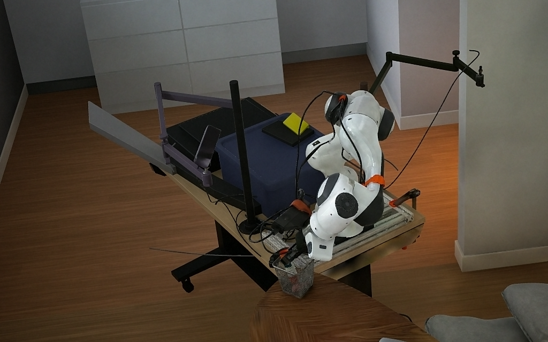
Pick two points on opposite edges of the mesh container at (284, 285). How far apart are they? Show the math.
Actual span: about 10.4 cm
Edges: (278, 278), (313, 274)
Span in pixels = sqrt((313 - 278)^2 + (278 - 274)^2) = 35 px
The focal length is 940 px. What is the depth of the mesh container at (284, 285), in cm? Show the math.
Distance from the camera = focal length * actual span / span in pixels = 940 * 10.4 / 35 = 279.3 cm
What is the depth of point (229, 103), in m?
3.235
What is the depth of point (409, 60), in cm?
367.9
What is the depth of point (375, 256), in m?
3.407
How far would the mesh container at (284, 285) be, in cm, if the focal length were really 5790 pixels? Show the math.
Distance from the camera = focal length * actual span / span in pixels = 5790 * 10.4 / 35 = 1720.5 cm
